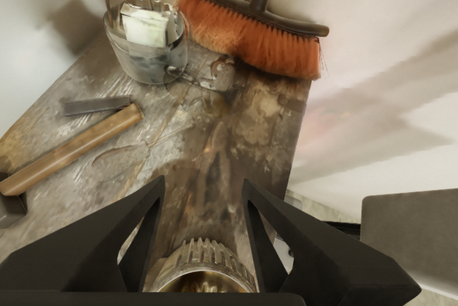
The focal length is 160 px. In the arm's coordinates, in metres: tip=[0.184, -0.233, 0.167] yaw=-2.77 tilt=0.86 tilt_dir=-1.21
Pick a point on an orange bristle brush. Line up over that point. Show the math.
Orange bristle brush: pixel (226, 14)
Where the gripper would land: (198, 200)
Gap right in the picture ≈ 0.042 m
Gap up in the picture ≈ 0.380 m
Picture right, in the arm's axes = (cos(yaw), sin(yaw)) = (cos(-2.77), sin(-2.77)) = (-0.932, -0.363)
Picture up, in the arm's axes = (-sin(yaw), cos(yaw)) = (0.363, -0.932)
Move = gap right × picture right + gap up × picture up = 0.042 × (-0.932, -0.363) + 0.380 × (0.363, -0.932) = (0.099, -0.369) m
Target = tip + move = (0.184, -0.233) + (0.099, -0.369) = (0.283, -0.602) m
Length of the move = √(0.099² + (-0.369)²) = 0.382 m
Lined up before the move (within 0.02 m)? 0.382 ≥ 0.02, so no
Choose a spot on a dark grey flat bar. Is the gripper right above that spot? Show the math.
Dark grey flat bar: pixel (67, 112)
Where the gripper would land: (198, 200)
Gap right in the picture ≈ -0.274 m
Gap up in the picture ≈ 0.161 m
Picture right, in the arm's axes = (cos(yaw), sin(yaw)) = (cos(-2.77), sin(-2.77)) = (-0.932, -0.363)
Picture up, in the arm's axes = (-sin(yaw), cos(yaw)) = (0.363, -0.932)
Move = gap right × picture right + gap up × picture up = -0.274 × (-0.932, -0.363) + 0.161 × (0.363, -0.932) = (0.314, -0.051) m
Target = tip + move = (0.184, -0.233) + (0.314, -0.051) = (0.498, -0.284) m
Length of the move = √(0.314² + (-0.051)²) = 0.318 m
Lined up (within 0.02 m)? 0.318 ≥ 0.02, so no
